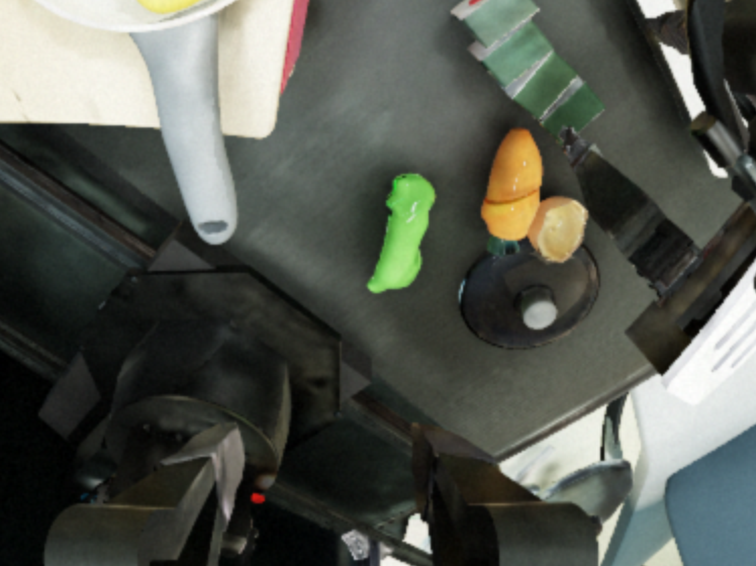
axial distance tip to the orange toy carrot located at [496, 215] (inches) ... 7
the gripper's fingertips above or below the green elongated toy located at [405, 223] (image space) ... below
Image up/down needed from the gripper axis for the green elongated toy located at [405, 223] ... up
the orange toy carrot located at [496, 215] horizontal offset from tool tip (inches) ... right: 4
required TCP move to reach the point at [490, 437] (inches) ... right: 6; down: 8; forward: 12
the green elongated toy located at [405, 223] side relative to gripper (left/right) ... right
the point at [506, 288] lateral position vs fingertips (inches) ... right: 5
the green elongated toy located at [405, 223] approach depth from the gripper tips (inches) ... 7
